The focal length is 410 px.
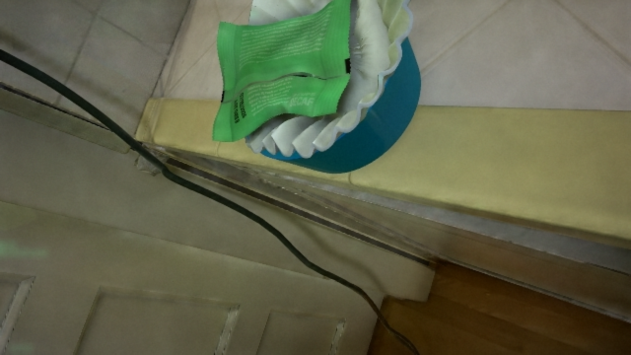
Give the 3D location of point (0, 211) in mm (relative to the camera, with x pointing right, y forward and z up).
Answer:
(-398, 520, -43)

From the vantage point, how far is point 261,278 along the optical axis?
85.4cm

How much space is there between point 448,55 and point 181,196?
0.418 m

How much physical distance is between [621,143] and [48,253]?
0.643m

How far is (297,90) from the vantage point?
9.21 inches

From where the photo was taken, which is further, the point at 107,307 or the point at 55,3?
the point at 107,307

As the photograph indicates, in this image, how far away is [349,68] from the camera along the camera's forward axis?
23.1 cm

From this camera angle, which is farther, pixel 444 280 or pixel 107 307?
pixel 444 280

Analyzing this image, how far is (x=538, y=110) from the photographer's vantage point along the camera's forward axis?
0.202m

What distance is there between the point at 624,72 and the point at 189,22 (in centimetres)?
45.2

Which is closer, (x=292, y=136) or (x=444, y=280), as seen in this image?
(x=292, y=136)

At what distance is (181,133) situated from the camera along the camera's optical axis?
0.421 m

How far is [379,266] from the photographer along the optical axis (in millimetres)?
933

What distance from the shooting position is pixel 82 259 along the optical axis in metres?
0.597

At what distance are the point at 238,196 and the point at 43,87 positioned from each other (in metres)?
0.287

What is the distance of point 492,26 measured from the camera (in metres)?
0.236

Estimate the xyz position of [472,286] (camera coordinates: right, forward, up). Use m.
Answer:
(0.408, 1.069, -0.283)
